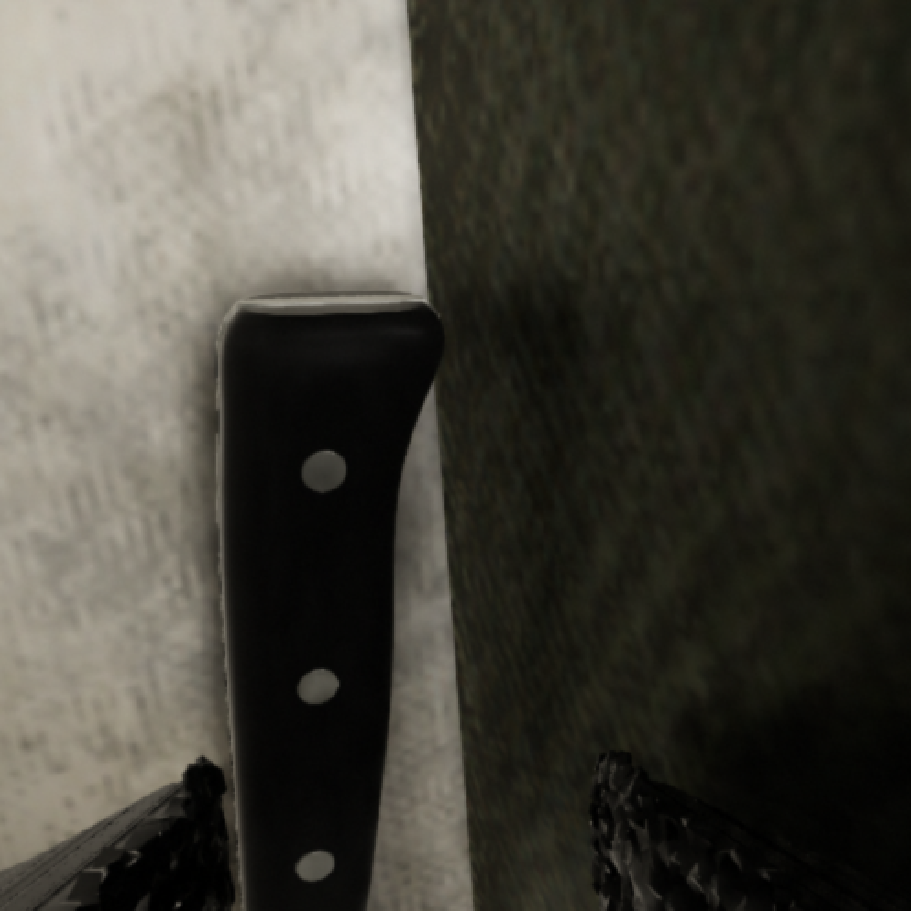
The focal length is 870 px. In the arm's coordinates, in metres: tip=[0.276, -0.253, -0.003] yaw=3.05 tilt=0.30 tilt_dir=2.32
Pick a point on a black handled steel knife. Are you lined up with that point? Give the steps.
Black handled steel knife: pixel (286, 413)
Going straight down, the gripper lands at: (367, 677)
Gap right in the picture ≈ -0.009 m
Gap up in the picture ≈ 0.040 m
Picture right, in the arm's axes = (cos(yaw), sin(yaw)) = (cos(3.05), sin(3.05)) = (-0.996, 0.091)
Picture up, in the arm's axes = (-sin(yaw), cos(yaw)) = (-0.091, -0.996)
Move = gap right × picture right + gap up × picture up = -0.009 × (-0.996, 0.091) + 0.040 × (-0.091, -0.996) = (0.005, -0.041) m
New position = tip + move = (0.276, -0.253) + (0.005, -0.041) = (0.281, -0.294) m
Length of the move = √(0.005² + (-0.041)²) = 0.041 m
Lined up (within 0.02 m)? 0.041 ≥ 0.02, so no
